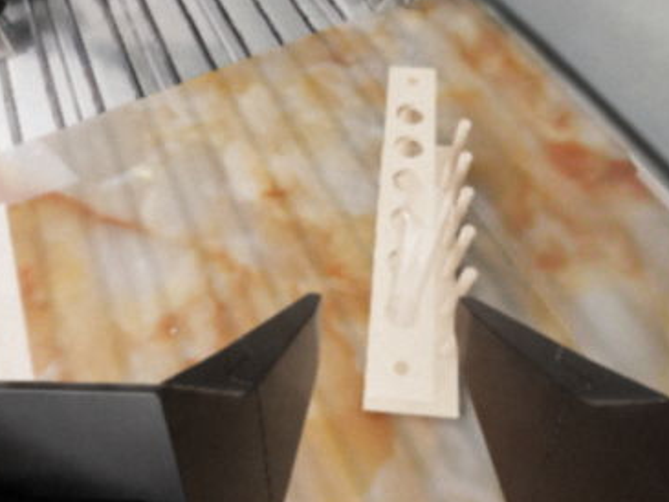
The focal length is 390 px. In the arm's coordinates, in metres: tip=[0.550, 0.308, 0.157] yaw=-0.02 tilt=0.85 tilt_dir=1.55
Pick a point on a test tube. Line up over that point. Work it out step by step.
Test tube: at (404, 294)
Spot straight below the gripper: (375, 372)
Gap right in the picture ≈ 0.011 m
Gap up in the picture ≈ 0.028 m
Picture right, in the arm's axes = (cos(yaw), sin(yaw)) = (cos(-0.02), sin(-0.02)) = (1.000, -0.020)
Picture up, in the arm's axes = (-sin(yaw), cos(yaw)) = (0.020, 1.000)
Move = gap right × picture right + gap up × picture up = 0.011 × (1.000, -0.020) + 0.028 × (0.020, 1.000) = (0.012, 0.028) m
Target = tip + move = (0.550, 0.308) + (0.012, 0.028) = (0.562, 0.336) m
Distance to move = √(0.012² + 0.028²) = 0.030 m
Lined up before moving (within 0.02 m)? 0.030 ≥ 0.02, so no
